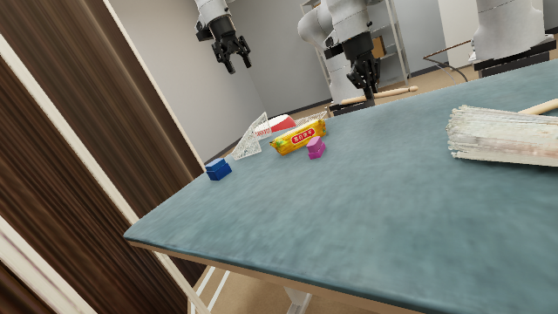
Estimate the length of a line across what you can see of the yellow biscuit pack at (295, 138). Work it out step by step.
True size ≈ 18.4 cm
Opposite edges: (275, 148), (325, 124)
Apparent size = sqrt((325 - 275)^2 + (148 - 124)^2) = 55 px
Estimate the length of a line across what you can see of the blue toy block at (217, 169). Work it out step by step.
True size ≈ 8.3 cm
Opposite edges: (208, 175), (228, 163)
Apparent size = sqrt((228 - 208)^2 + (175 - 163)^2) = 23 px
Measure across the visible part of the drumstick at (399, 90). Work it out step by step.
True size ≈ 11.4 cm
Opposite edges: (374, 96), (418, 87)
Apparent size = sqrt((418 - 374)^2 + (96 - 87)^2) = 45 px
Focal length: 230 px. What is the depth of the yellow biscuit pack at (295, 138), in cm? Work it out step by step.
Distance = focal length * true size / apparent size = 230 * 18.4 / 55 = 76.9 cm
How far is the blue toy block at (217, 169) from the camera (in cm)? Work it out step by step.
Distance = focal length * true size / apparent size = 230 * 8.3 / 23 = 83.0 cm
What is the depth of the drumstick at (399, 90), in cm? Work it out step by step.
Distance = focal length * true size / apparent size = 230 * 11.4 / 45 = 58.3 cm
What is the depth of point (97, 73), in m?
1.023
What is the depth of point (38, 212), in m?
0.567
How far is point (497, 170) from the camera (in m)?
0.328
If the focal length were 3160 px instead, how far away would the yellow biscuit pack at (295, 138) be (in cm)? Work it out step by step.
Distance = focal length * true size / apparent size = 3160 * 18.4 / 55 = 1057.2 cm
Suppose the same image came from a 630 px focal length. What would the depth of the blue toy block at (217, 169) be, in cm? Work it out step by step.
Distance = focal length * true size / apparent size = 630 * 8.3 / 23 = 227.3 cm
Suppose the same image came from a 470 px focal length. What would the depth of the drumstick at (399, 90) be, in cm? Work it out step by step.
Distance = focal length * true size / apparent size = 470 * 11.4 / 45 = 119.1 cm
